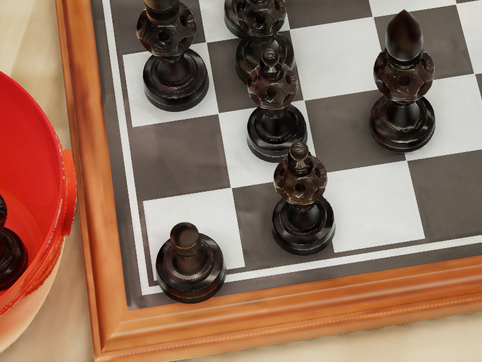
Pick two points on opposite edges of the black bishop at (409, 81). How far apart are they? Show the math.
Physical span ≈ 2.5 cm
Opposite edges: (374, 81), (432, 81)
Span in pixels = 432 - 374 = 58 px
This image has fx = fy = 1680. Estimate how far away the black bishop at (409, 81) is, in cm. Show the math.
Depth = focal length × physical span / span in pixels = 1680 × 2.5 / 58 = 72.4 cm
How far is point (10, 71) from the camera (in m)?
0.81
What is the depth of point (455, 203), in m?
0.74
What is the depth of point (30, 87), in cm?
80.6
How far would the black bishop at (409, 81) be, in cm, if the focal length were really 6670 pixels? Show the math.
Depth = focal length × physical span / span in pixels = 6670 × 2.5 / 58 = 287.5 cm
